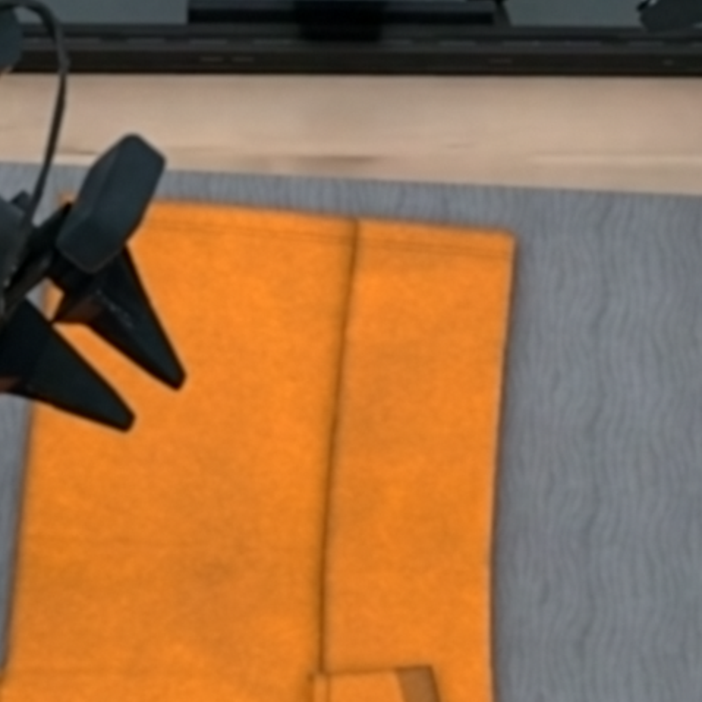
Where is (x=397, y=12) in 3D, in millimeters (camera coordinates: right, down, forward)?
(24, -175, 2841)

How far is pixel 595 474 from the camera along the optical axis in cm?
257.4

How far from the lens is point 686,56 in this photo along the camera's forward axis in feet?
9.303

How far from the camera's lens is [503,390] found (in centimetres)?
260.6

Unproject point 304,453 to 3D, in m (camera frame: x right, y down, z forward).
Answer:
(-0.022, 0.048, 2.572)

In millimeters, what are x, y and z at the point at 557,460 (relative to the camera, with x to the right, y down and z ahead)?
(97, 52, 2579)

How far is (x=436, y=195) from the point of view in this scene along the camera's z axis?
8.816ft

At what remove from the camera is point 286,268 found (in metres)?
2.647

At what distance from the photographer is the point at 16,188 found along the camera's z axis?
268.2 cm

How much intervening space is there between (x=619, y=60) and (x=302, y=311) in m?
0.294

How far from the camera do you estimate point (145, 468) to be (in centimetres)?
256.3

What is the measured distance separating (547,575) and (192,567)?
164 mm

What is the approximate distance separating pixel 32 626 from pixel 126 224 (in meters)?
0.279

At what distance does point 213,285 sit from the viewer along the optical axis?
2.639 metres

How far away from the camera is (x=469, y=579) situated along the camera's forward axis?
2.520m

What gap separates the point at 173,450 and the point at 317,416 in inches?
2.78

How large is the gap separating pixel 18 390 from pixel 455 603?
0.823 ft
